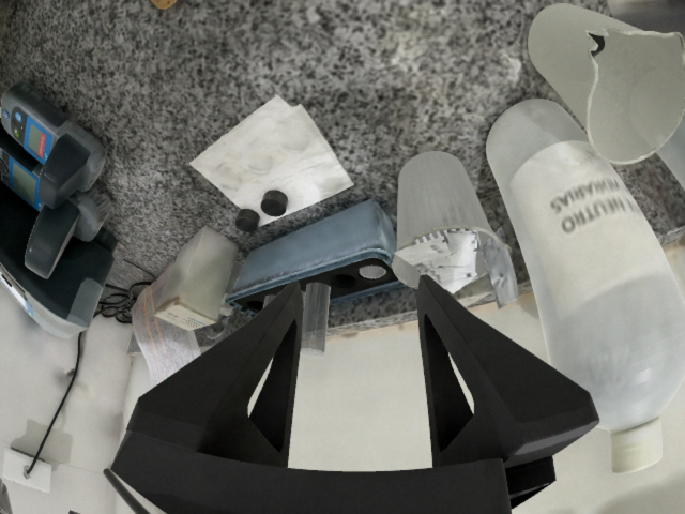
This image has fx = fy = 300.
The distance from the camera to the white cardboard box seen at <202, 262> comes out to 302 millimetres.
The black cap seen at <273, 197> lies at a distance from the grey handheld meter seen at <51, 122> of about 244 millimetres.
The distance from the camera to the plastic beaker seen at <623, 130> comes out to 113 millimetres.
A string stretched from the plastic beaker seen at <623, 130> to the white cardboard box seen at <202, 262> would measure 388 millimetres.
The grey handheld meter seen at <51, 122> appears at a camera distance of 161 millimetres.
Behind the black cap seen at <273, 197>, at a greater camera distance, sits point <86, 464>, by 126 millimetres.
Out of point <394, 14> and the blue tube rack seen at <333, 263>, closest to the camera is point <394, 14>.
